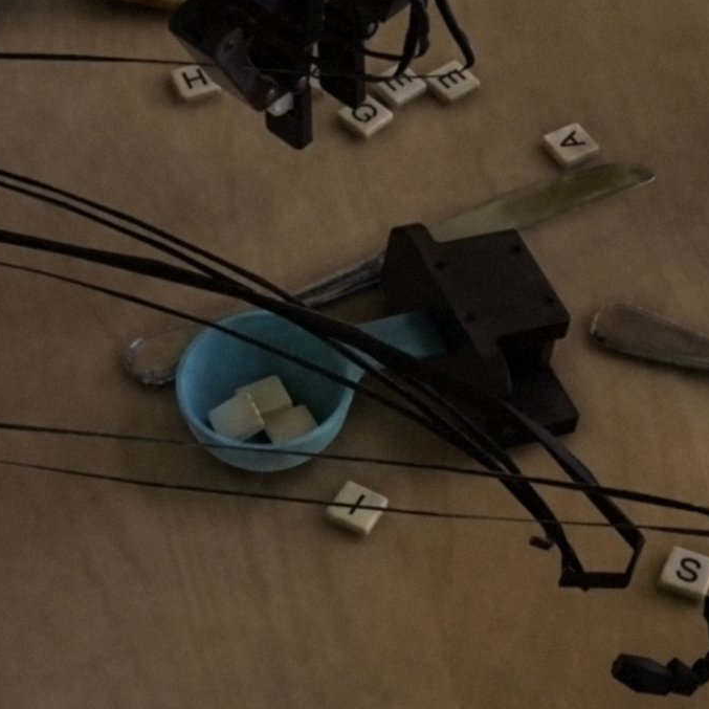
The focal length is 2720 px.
Query: The fork at <655, 335> is how far from the camera? Report lengths in centimeters. Round it. Answer in JSON.
Result: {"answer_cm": 113}
Query: Say how far the fork at <655, 335> is from the single letter tile at <576, 143>. Report lengths in centimeters. Round it. Answer in JSON.
Result: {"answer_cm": 11}
Query: Let me know the depth of the single letter tile at <576, 143>. Report lengths in centimeters. Round it. Answer in JSON.
Result: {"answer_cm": 120}
Query: Estimate the distance between the camera and the surface at <602, 102>. Report lengths in centimeters. Round it. Answer in JSON.
Result: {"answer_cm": 123}
Query: What's the z-distance of the table knife at <489, 217> from the camera? Report lengths in centimeters. Round it. Answer in JSON.
Result: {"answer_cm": 118}
Query: Compute the depth of the surface at <248, 419> in camera coordinates. Report lengths in centimeters. Round it. Answer in JSON.
Result: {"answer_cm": 109}
